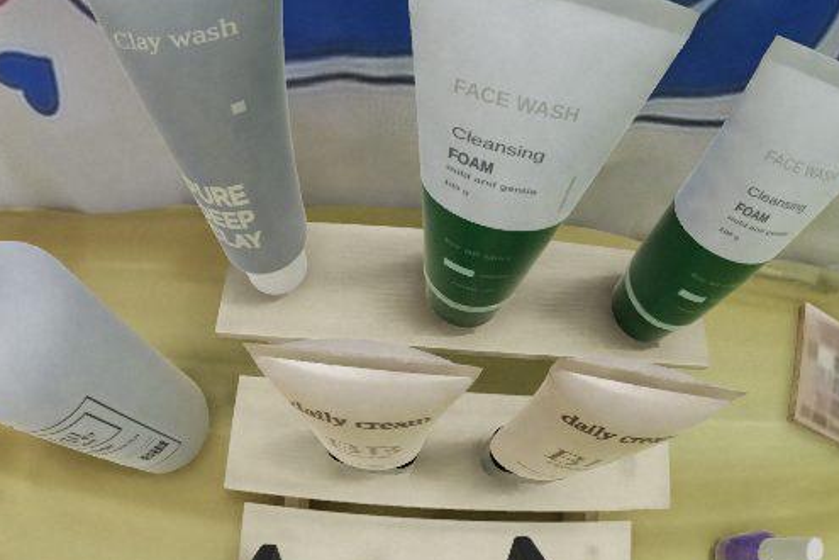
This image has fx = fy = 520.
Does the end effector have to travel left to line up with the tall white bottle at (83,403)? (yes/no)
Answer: Yes.
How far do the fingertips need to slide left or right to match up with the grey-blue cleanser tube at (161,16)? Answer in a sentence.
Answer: Relative to the jaws, the side-to-side position of the grey-blue cleanser tube at (161,16) is 43 millimeters to the left.
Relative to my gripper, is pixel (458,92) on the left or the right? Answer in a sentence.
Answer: With the gripper as reference, pixel (458,92) sits to the right.
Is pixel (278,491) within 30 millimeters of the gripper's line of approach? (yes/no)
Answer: No.
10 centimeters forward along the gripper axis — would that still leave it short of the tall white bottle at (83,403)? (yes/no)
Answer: No.
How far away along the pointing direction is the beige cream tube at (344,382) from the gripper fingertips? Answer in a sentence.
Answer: Along the tool axis, the beige cream tube at (344,382) sits beyond the tool tip by 16 millimeters.
